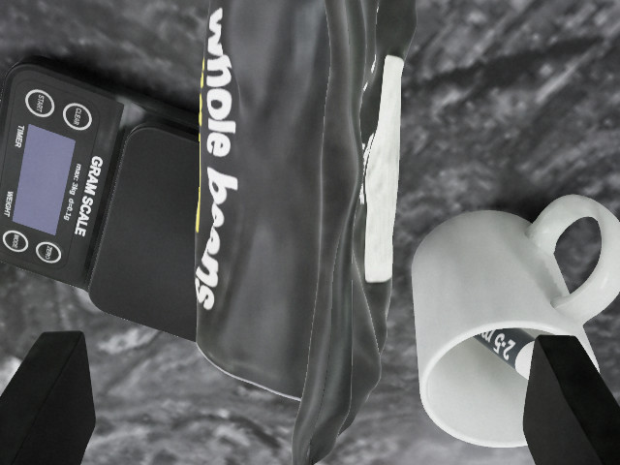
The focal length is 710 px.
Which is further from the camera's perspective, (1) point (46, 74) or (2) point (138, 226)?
(2) point (138, 226)

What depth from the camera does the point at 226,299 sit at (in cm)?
21.5

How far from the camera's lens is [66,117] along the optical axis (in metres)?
0.356

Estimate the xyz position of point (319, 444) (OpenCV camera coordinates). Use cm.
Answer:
(0.2, 4.9, 16.3)

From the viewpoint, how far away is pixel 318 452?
0.541 feet

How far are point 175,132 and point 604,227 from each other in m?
0.205

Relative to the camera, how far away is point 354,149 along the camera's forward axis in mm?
148

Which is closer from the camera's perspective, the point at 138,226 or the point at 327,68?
the point at 327,68

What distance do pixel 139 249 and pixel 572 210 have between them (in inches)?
8.90

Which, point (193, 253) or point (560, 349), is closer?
point (560, 349)

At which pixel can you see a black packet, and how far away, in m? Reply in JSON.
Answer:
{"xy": [315, 339], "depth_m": 0.157}

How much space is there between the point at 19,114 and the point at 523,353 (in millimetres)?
275

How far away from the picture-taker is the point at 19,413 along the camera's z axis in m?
0.100

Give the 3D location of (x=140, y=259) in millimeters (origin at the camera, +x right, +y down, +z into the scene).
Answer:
(-92, 14, 385)

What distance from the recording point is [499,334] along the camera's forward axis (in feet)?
1.149

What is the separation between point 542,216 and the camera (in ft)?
1.202

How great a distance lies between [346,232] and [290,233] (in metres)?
0.051

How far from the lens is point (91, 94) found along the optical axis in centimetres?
34.9
